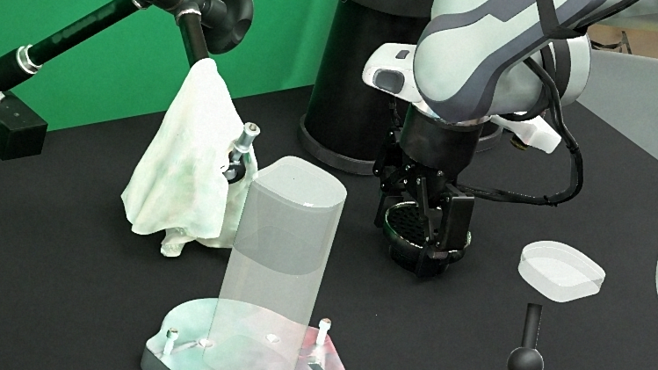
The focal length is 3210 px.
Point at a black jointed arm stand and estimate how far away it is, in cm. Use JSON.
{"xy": [22, 127], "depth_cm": 314.8}
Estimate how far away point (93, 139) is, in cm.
324.3
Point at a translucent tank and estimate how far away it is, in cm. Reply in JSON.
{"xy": [290, 283], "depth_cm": 282.8}
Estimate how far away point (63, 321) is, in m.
2.929
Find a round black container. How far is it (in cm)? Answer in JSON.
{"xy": [410, 254], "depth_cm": 316.4}
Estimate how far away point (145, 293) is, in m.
3.011
